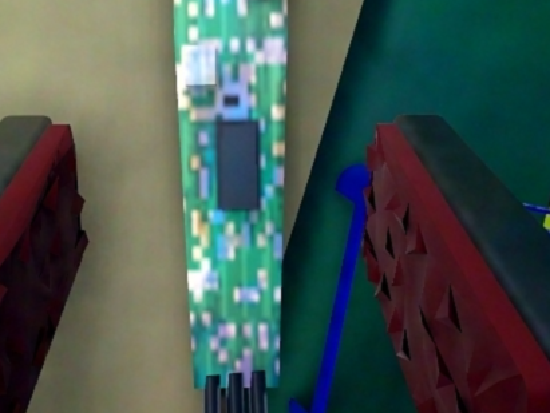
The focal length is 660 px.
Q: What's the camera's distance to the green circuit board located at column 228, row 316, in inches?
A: Depth: 3.5 in.
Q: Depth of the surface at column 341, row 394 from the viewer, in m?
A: Depth: 0.923 m.
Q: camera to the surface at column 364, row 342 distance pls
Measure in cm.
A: About 92.1 cm.
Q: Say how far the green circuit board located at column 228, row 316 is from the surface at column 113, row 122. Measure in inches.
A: My estimate is 1.2 in.
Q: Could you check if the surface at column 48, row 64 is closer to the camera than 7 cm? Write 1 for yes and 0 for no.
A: 0
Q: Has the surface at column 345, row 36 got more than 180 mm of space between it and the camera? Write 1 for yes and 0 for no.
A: 0
